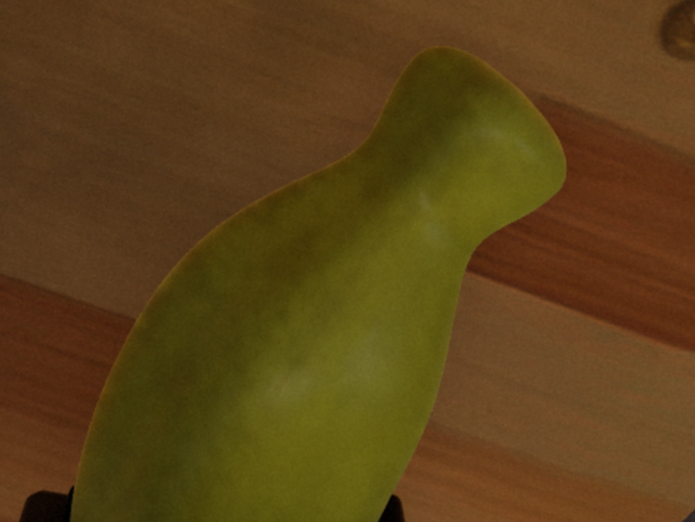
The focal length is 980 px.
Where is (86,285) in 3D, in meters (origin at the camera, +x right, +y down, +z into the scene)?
(-0.041, 0.004, 0.151)

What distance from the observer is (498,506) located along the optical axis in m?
0.179

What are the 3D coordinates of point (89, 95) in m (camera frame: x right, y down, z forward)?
(-0.035, -0.022, 0.131)

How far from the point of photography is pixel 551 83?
12.9 cm

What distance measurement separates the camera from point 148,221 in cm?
14.4

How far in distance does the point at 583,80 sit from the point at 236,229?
0.063 m

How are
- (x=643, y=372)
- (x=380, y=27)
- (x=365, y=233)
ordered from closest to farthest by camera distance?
(x=365, y=233) → (x=380, y=27) → (x=643, y=372)

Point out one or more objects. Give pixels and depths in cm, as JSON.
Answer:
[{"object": "yellow banana toy", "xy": [363, 278], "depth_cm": 7.8}]

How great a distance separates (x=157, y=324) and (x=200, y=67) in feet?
0.178

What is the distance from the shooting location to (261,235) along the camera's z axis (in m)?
0.082

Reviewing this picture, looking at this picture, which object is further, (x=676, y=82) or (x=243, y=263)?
(x=676, y=82)

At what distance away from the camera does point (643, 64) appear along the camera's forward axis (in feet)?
0.418

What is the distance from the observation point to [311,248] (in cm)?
7.9

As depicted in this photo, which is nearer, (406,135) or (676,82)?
(406,135)

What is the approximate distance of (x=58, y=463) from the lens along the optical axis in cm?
17.6

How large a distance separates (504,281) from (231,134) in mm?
46

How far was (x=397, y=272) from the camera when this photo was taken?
3.11 inches

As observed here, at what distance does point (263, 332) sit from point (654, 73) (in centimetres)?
7.4
